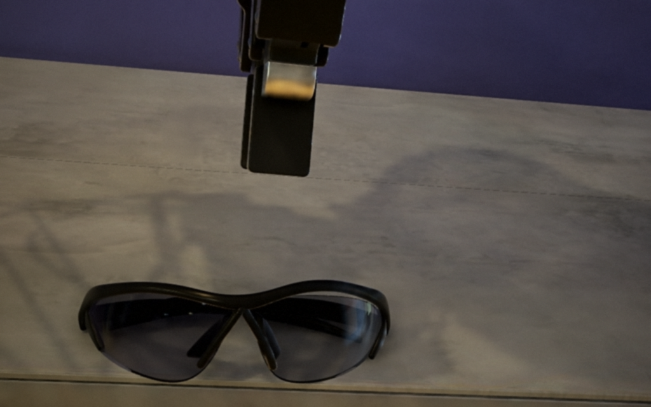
**Question:** Where along the depth axis is the black sunglasses at (318, 339), counting from the camera? Report lengths in m.
**Answer:** 0.342 meters.

**Question:** Where along the depth axis is pixel (529, 75), counting from the camera? Report lengths in m.
**Answer:** 0.791 meters.

**Question:** Where along the depth axis is pixel (487, 383), counting from the camera? Report lengths in m.
**Answer:** 0.362 meters.

**Question:** Where along the depth axis is pixel (440, 173), counting from the camera? Report lengths in m.
**Answer:** 0.583 meters.

**Question:** Where along the depth axis is pixel (83, 306), counting from the camera? Report lengths in m.
**Answer:** 0.360 meters.

**Question:** Where along the depth axis is pixel (51, 362), counting from the camera? Report lengths in m.
**Answer:** 0.342 meters.

**Question:** How far away from the viewer does pixel (560, 372) sit? Report lengths in m.
**Answer:** 0.375 meters.

**Question:** Pixel (529, 75) from the black sunglasses at (318, 339), distance? Report lengths in m.
**Answer:** 0.521 meters.

